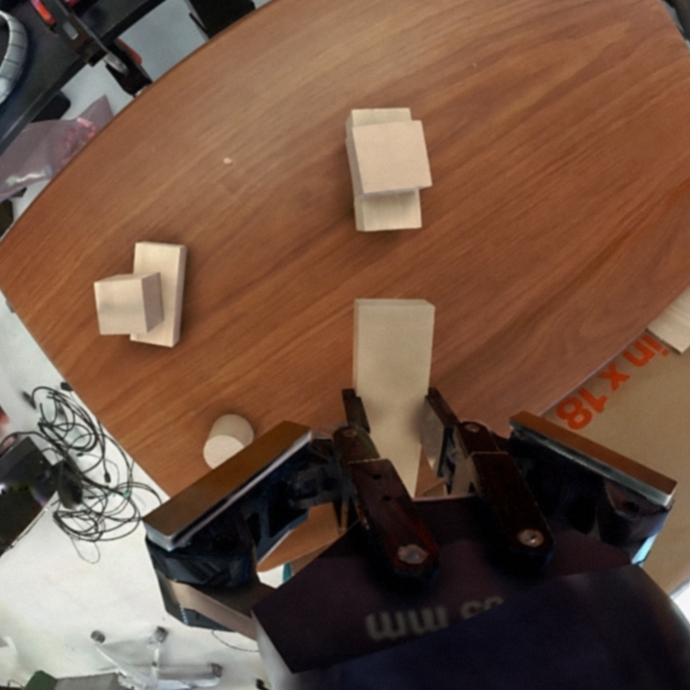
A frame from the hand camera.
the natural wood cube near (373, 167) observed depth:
15.6 centimetres
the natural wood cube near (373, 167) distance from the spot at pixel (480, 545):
14.0 centimetres
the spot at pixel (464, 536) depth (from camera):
8.1 centimetres
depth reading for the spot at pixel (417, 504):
9.4 centimetres
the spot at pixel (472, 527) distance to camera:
8.4 centimetres
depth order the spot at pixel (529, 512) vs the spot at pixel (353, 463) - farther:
The spot at pixel (353, 463)
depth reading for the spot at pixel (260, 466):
9.7 centimetres
